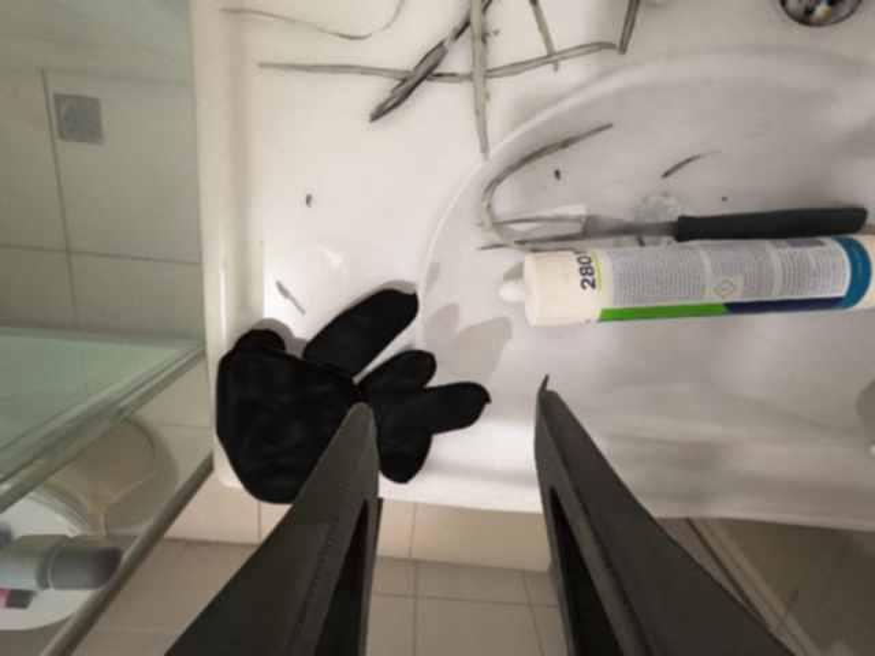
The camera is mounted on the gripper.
Query: How far to the side of the end effector does the dark sealant strip at (388,107) lie?
Result: Roughly 0.027 m left for the dark sealant strip at (388,107).
Query: How much more must the gripper move forward for its fingers to be level with the black glove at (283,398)?
Result: About 0.092 m, forward only.
Query: Relative to where the hand is now, is the black handled carving fork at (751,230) left or right?
Result: Right, as far as I can tell.
Query: Left/right offset of the black glove with respect to the end effector?
Result: Roughly 0.086 m left.
Query: Is the closest approach of the TCP's axis to the wide sealant strip at (480,73) within 0.01 m?
Result: Nope
